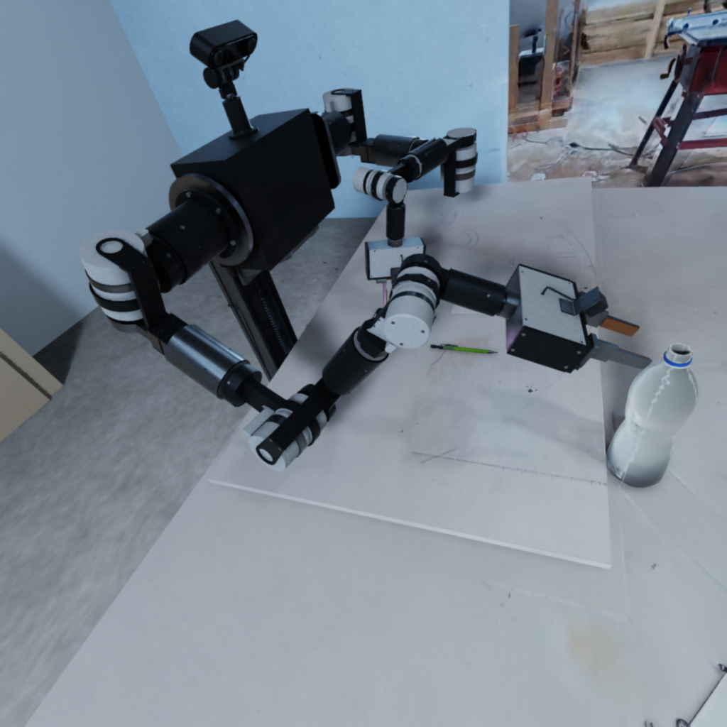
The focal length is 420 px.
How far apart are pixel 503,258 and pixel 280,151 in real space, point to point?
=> 68.1 cm
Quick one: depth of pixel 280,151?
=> 95.7 cm
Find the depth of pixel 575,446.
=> 74.8 cm
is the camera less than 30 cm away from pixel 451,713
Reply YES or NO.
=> NO
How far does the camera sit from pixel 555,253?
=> 119.4 cm
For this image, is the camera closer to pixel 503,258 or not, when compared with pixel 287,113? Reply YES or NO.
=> NO
